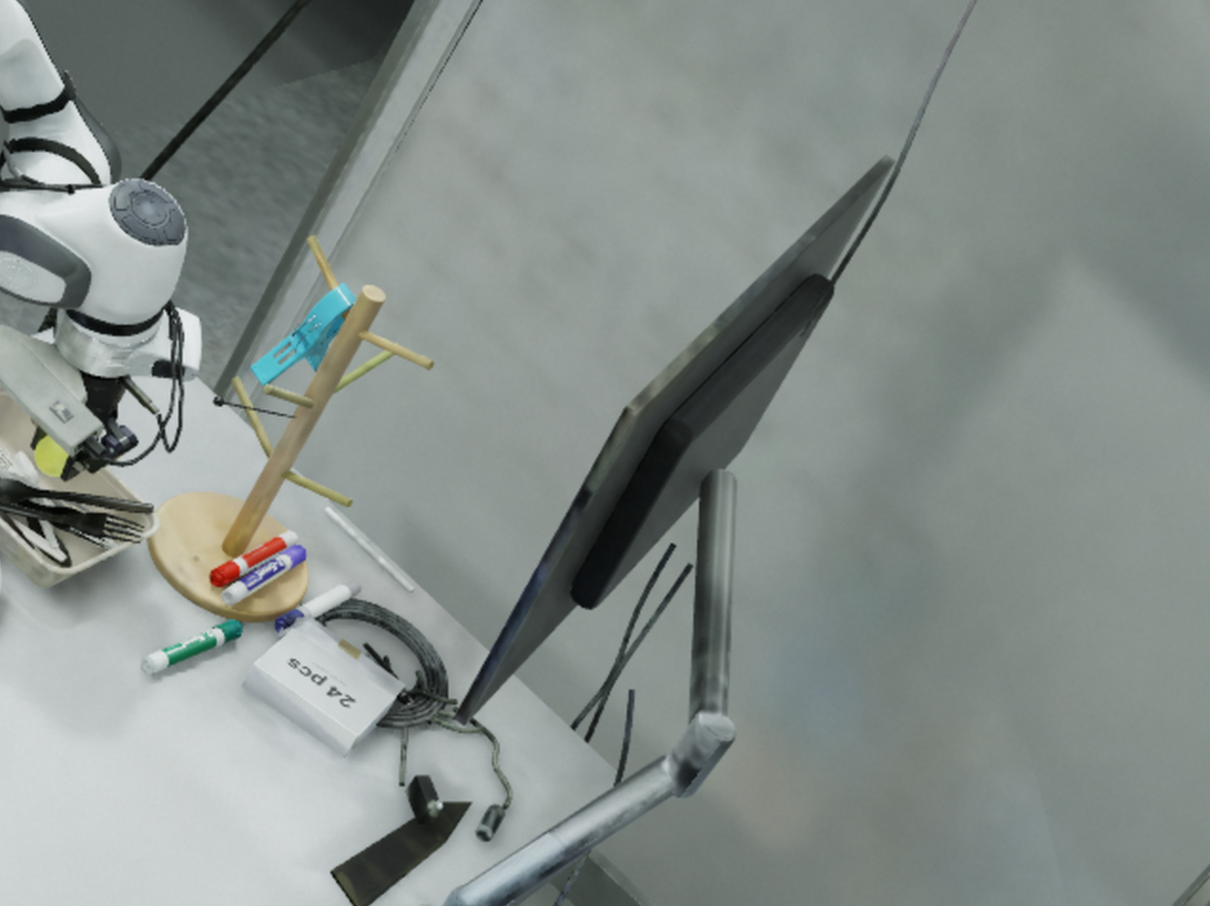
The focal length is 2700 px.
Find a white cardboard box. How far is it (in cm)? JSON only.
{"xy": [306, 686], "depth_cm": 248.1}
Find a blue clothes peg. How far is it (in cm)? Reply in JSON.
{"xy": [312, 339], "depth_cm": 246.5}
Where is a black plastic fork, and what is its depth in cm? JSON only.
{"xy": [18, 489], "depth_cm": 250.3}
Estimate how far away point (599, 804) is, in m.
2.322
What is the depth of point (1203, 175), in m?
2.747
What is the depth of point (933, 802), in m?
3.124
